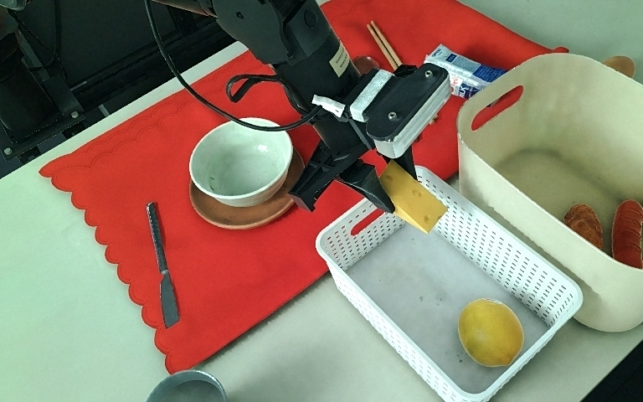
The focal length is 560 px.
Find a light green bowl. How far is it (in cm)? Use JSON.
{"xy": [228, 178], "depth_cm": 71.3}
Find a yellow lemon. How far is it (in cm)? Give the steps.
Position in the image: (491, 342)
Opposite edges: (468, 354), (512, 311)
Apparent size = √((512 - 468)² + (354 - 311)²) = 62 px
True size ≈ 5.8 cm
Distance from the camera = focal length × true size / apparent size = 560 × 5.8 / 62 = 52.4 cm
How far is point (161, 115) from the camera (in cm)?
81.1
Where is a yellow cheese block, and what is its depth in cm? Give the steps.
Position in the image: (393, 181)
Opposite edges: (380, 175), (436, 224)
Apparent size = √((436 - 380)² + (224 - 175)²) = 74 px
True size ≈ 7.0 cm
Distance from the camera = focal length × true size / apparent size = 560 × 7.0 / 74 = 53.0 cm
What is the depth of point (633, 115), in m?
0.561
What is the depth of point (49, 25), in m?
1.032
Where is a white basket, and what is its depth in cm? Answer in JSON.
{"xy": [419, 278], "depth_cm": 60.5}
